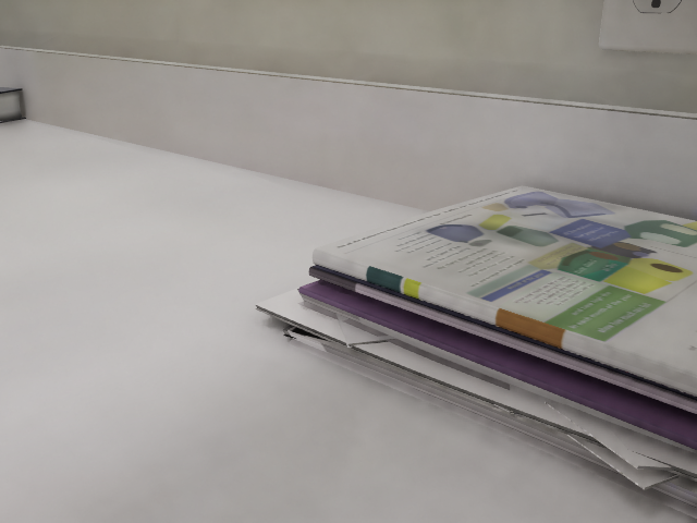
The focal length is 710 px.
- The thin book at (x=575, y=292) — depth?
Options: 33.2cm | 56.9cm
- 33.2cm
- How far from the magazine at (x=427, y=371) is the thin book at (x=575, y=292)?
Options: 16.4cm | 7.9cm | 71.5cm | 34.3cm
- 7.9cm
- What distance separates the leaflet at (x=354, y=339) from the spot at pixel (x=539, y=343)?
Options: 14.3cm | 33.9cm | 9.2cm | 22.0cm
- 9.2cm
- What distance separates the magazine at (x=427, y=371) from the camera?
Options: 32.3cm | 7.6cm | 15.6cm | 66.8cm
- 32.3cm
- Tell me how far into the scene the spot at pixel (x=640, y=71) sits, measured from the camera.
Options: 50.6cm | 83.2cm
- 50.6cm
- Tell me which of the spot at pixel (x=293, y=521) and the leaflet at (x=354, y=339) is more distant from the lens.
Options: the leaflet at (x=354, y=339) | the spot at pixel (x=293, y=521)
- the leaflet at (x=354, y=339)
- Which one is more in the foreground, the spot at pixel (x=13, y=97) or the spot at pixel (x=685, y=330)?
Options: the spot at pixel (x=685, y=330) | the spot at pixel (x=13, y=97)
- the spot at pixel (x=685, y=330)
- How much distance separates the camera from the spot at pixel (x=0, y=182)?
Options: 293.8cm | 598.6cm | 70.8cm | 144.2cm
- 70.8cm
